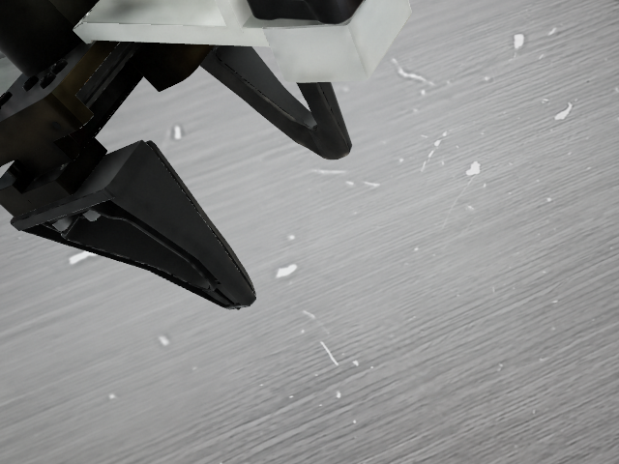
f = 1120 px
Quick one: depth of the surface at x=268, y=333?
~64.1 centimeters
What's the range from the camera to the surface at x=442, y=88?
~72.4 centimeters
Between the surface at x=553, y=129 and the surface at x=224, y=432, which is further from where the shot was taken?
the surface at x=553, y=129
Tell me the distance between the camera and the surface at x=294, y=339.
~64.0 centimeters
What distance separates the surface at x=602, y=348 from the camera?
~64.8 centimeters
Is distance camera to the surface at x=573, y=329 smaller than 30 centimeters?
no
